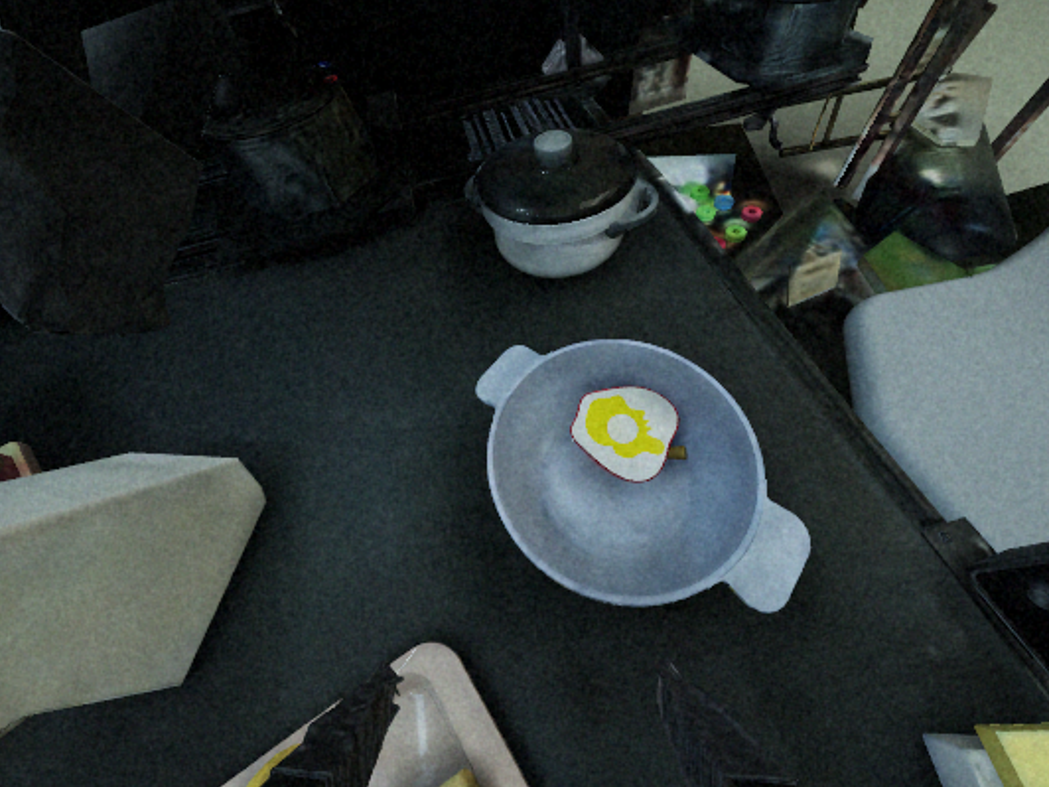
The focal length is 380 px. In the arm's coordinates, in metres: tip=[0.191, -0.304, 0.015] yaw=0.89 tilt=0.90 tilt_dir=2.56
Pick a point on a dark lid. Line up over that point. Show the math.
Dark lid: pixel (541, 174)
Spot straight below the gripper: (554, 645)
Error right in the picture ≈ 0.008 m (measured in the arm's xy plane; from this camera angle, the point appears left of the landing spot)
Error up in the picture ≈ 0.262 m
Picture right, in the arm's axes = (cos(yaw), sin(yaw)) = (cos(0.89), sin(0.89)) = (0.629, 0.777)
Picture up, in the arm's axes = (-sin(yaw), cos(yaw)) = (-0.777, 0.629)
Move = error right × picture right + error up × picture up = 0.008 × (0.629, 0.777) + 0.262 × (-0.777, 0.629) = (-0.199, 0.171) m
Target = tip + move = (0.191, -0.304) + (-0.199, 0.171) = (-0.008, -0.133) m
Length of the move = √((-0.199)² + 0.171²) = 0.262 m
Lined up to begin with (within 0.02 m)? 0.262 ≥ 0.02, so no
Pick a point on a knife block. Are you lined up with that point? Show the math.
Knife block: pixel (97, 578)
Spot straight below the gripper: (554, 645)
Error right in the picture ≈ -0.175 m
Error up in the picture ≈ 0.024 m
Picture right, in the arm's axes = (cos(yaw), sin(yaw)) = (cos(0.89), sin(0.89)) = (0.629, 0.777)
Picture up, in the arm's axes = (-sin(yaw), cos(yaw)) = (-0.777, 0.629)
Move = error right × picture right + error up × picture up = -0.175 × (0.629, 0.777) + 0.024 × (-0.777, 0.629) = (-0.129, -0.121) m
Target = tip + move = (0.191, -0.304) + (-0.129, -0.121) = (0.062, -0.425) m
Length of the move = √((-0.129)² + (-0.121)²) = 0.177 m
Lined up (within 0.02 m)? 0.177 ≥ 0.02, so no
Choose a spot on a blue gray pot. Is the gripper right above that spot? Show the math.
Blue gray pot: pixel (584, 529)
Spot straight below the gripper: (554, 645)
Error right in the picture ≈ 0.019 m
Error up in the picture ≈ 0.049 m
Picture right, in the arm's axes = (cos(yaw), sin(yaw)) = (cos(0.89), sin(0.89)) = (0.629, 0.777)
Picture up, in the arm's axes = (-sin(yaw), cos(yaw)) = (-0.777, 0.629)
Move = error right × picture right + error up × picture up = 0.019 × (0.629, 0.777) + 0.049 × (-0.777, 0.629) = (-0.026, 0.046) m
Target = tip + move = (0.191, -0.304) + (-0.026, 0.046) = (0.165, -0.258) m
Length of the move = √((-0.026)² + 0.046²) = 0.053 m
Lined up (within 0.02 m)? 0.053 ≥ 0.02, so no
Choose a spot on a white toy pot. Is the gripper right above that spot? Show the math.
White toy pot: pixel (557, 243)
Spot straight below the gripper: (554, 645)
Error right in the picture ≈ 0.015 m
Error up in the picture ≈ 0.223 m
Picture right, in the arm's axes = (cos(yaw), sin(yaw)) = (cos(0.89), sin(0.89)) = (0.629, 0.777)
Picture up, in the arm's axes = (-sin(yaw), cos(yaw)) = (-0.777, 0.629)
Move = error right × picture right + error up × picture up = 0.015 × (0.629, 0.777) + 0.223 × (-0.777, 0.629) = (-0.164, 0.152) m
Target = tip + move = (0.191, -0.304) + (-0.164, 0.152) = (0.027, -0.152) m
Length of the move = √((-0.164)² + 0.152²) = 0.224 m
Lined up (within 0.02 m)? 0.224 ≥ 0.02, so no
